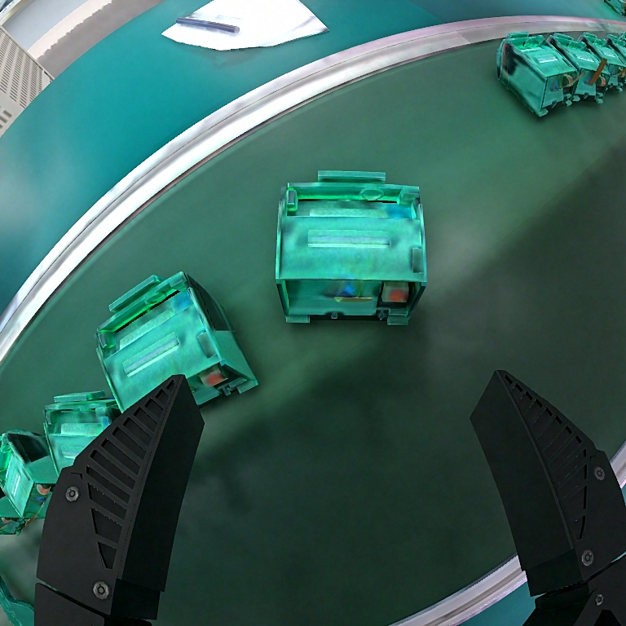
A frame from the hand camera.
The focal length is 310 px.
lateral correction for the thin rod near (200, 23):
Left
the thin rod near (200, 23) forward offset from fingertips along the approach axis:
24.8 cm
forward gap from fingertips along the approach axis to the spot at pixel (143, 100):
19.0 cm
the spot at pixel (615, 264) horizontal side vs hand:
Right
the spot at pixel (127, 135) horizontal side vs hand:
Left
required lateral move for the spot at pixel (143, 100):
Left
